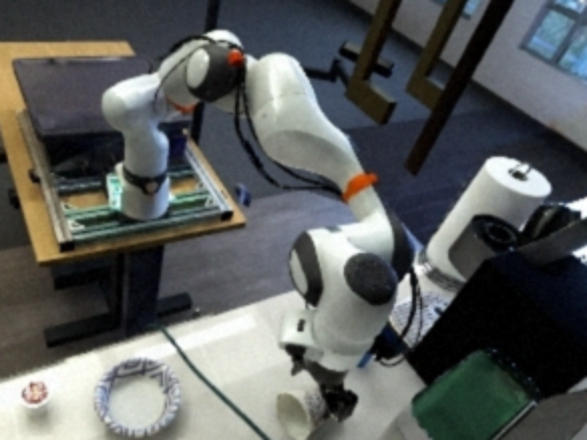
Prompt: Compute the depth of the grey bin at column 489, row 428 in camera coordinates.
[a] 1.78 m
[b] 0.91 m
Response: b

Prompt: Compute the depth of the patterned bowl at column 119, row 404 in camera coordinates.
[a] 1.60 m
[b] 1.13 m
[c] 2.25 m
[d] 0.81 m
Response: d

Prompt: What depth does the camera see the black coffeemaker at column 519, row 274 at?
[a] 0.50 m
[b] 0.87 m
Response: b

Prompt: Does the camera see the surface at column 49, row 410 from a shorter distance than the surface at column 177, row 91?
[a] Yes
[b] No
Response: a

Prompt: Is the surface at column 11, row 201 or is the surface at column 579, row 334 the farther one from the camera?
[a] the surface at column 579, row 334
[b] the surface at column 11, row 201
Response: b

